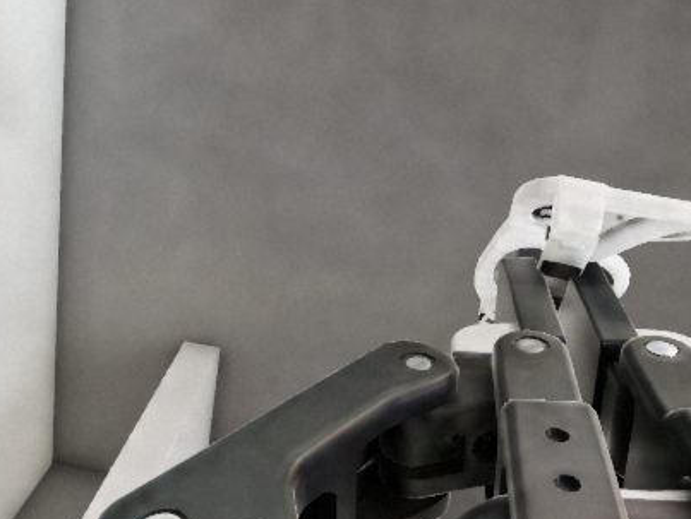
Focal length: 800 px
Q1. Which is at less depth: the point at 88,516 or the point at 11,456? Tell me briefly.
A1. The point at 88,516 is closer to the camera.

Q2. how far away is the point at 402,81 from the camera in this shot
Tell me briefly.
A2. It's 383 mm away.

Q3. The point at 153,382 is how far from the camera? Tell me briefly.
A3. It's about 461 mm away.

